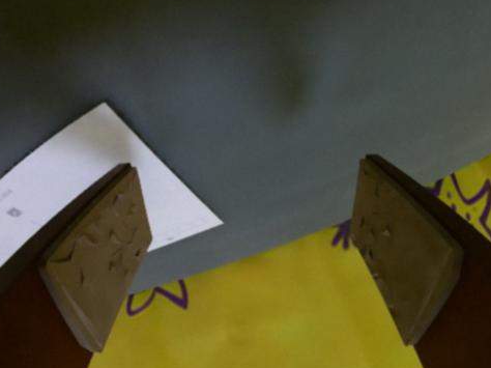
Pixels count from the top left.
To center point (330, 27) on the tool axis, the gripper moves 0.9 inches right and 1.8 inches up.
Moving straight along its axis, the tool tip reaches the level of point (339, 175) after 2.9 inches.
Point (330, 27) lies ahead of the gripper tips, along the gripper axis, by 0.7 inches.
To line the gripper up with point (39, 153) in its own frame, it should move 2.6 inches left and 0.5 inches up.
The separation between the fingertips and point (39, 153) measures 2.7 inches.
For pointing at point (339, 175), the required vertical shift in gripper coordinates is down.
